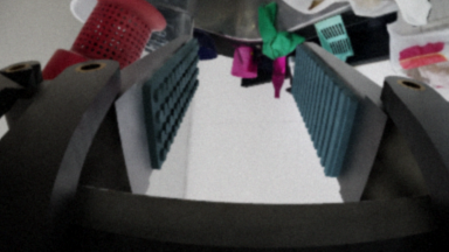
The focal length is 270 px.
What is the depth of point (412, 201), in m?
0.02
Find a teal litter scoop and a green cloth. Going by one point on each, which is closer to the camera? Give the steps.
Teal litter scoop: at (334, 22), depth ≈ 66.0 cm
Green cloth: at (277, 37), depth ≈ 79.8 cm
Depths: 66.0 < 79.8
Answer: teal litter scoop
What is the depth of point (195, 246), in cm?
1.8
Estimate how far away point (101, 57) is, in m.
0.18
